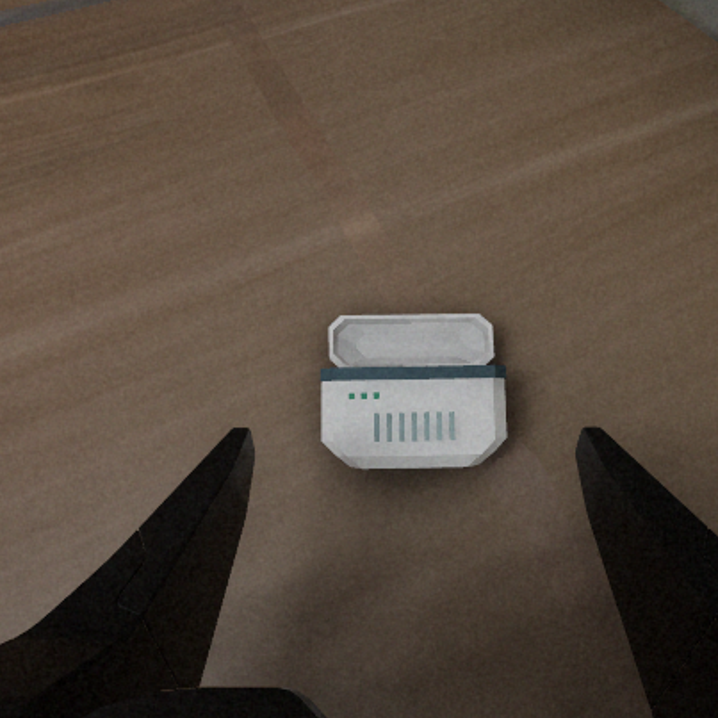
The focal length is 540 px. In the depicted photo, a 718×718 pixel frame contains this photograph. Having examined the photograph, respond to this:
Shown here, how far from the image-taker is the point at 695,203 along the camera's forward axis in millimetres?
240

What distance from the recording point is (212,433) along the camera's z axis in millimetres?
202

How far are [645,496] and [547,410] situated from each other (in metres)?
0.09

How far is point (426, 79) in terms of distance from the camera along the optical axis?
296mm

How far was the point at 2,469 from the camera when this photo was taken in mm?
201

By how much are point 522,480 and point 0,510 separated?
0.18m

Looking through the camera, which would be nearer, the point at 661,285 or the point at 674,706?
the point at 674,706

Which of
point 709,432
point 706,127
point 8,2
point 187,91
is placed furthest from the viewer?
point 8,2

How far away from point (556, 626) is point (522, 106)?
0.815 ft

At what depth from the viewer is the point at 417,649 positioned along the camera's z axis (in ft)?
0.54

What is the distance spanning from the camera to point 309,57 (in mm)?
312

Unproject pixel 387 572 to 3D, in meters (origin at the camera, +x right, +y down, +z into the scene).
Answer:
(0.010, 0.067, 0.175)

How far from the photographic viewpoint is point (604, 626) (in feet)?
0.54

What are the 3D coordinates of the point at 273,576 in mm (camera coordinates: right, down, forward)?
(-26, 67, 177)

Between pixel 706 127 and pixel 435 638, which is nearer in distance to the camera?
pixel 435 638

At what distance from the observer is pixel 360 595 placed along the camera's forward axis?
17.3cm

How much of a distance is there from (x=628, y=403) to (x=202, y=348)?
0.17 metres

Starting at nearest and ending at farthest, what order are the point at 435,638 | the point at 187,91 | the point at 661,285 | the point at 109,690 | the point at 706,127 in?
the point at 109,690
the point at 435,638
the point at 661,285
the point at 706,127
the point at 187,91

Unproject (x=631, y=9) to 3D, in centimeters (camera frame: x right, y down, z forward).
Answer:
(17.4, -22.3, 32.0)

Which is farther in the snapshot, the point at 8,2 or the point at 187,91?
the point at 8,2

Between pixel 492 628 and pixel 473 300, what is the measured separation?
120mm

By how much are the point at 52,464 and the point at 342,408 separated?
0.11 metres

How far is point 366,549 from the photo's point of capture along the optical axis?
179 millimetres
